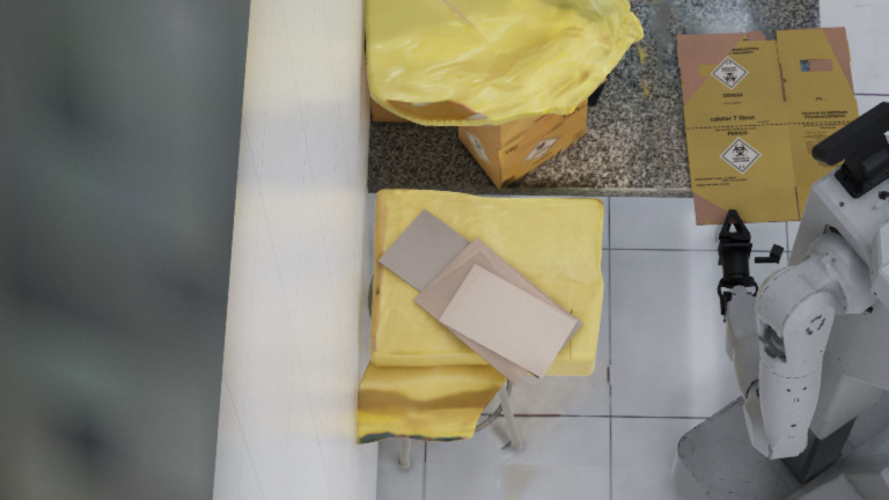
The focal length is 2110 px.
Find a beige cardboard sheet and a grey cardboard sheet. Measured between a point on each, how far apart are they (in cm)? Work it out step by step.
Beige cardboard sheet: at (524, 317), depth ≈ 441.6 cm
Grey cardboard sheet: at (423, 247), depth ≈ 447.5 cm
Gap in the image plane ≈ 26.0 cm
Depth gap = 447.5 - 441.6 = 5.9 cm
Total distance = √(gap in the image plane² + depth gap²) = √(26.0² + 5.9²) = 26.7 cm
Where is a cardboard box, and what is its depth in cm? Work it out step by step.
Pixel: (572, 125)
Edges: (475, 159), (585, 135)
Size in the image = √((585 - 475)² + (159 - 135)²) = 113 px
True size ≈ 25.1 cm
Distance = focal length × true size / size in the image = 2110 × 25.1 / 113 = 468.7 cm
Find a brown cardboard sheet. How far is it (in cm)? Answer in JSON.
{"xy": [454, 273], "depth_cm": 445.0}
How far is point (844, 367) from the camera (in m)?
4.110
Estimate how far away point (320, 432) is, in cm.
359.6
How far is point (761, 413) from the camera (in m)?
4.110
